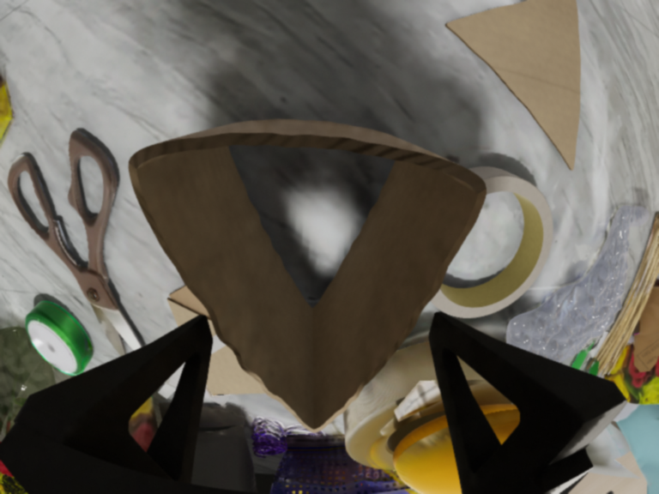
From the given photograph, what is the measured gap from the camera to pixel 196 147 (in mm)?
66

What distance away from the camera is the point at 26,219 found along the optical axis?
5.94 inches

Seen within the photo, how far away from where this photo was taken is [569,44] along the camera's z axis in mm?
119

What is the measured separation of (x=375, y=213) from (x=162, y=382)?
0.13m

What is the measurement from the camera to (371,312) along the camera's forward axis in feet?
0.39

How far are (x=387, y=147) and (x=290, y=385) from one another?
10.3 cm

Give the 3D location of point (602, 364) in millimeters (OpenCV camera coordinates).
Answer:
(333, 143, 244)

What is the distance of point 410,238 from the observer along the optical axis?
0.11 meters

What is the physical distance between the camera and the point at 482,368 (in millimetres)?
76

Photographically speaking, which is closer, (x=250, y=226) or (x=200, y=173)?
(x=200, y=173)

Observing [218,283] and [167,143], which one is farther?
[218,283]

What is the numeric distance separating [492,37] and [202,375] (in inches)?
8.47

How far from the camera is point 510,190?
0.468 feet

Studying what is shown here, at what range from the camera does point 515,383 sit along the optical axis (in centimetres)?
6.0

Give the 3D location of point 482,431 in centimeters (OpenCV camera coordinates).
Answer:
(5.3, 6.4, 8.2)

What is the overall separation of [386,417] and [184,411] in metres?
0.15

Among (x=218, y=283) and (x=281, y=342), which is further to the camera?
(x=281, y=342)

